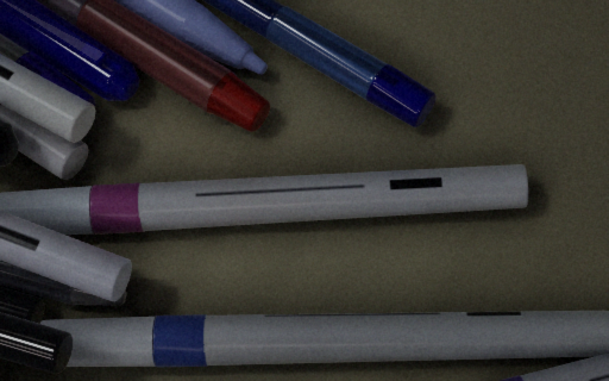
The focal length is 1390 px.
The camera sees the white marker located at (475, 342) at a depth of 32.4 centimetres.
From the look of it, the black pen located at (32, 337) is 31.2 centimetres from the camera.
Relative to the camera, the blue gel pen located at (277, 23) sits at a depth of 36.1 centimetres.
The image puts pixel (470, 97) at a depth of 36.2 centimetres.
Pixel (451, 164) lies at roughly 35.4 centimetres from the camera.
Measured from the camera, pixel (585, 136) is 35.5 centimetres away.
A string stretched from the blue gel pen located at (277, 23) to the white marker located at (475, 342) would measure 9.9 centimetres.
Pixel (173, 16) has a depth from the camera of 36.3 centimetres.
